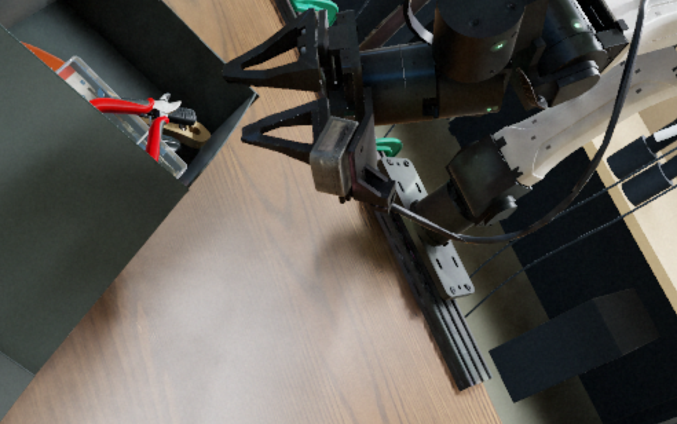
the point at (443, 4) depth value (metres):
0.463
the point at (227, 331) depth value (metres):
0.623
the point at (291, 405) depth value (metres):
0.626
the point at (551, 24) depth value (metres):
0.534
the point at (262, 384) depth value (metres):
0.616
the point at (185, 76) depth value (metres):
0.719
